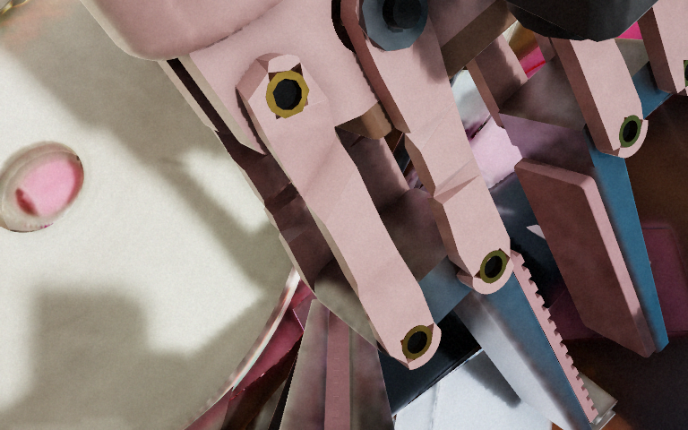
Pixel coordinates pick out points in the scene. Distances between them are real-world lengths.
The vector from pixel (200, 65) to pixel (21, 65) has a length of 16.7cm.
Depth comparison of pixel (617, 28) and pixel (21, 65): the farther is pixel (21, 65).
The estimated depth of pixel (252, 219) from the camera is 18.9cm.
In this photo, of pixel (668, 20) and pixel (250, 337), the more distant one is pixel (250, 337).
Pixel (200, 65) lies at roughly 8.0cm from the camera.
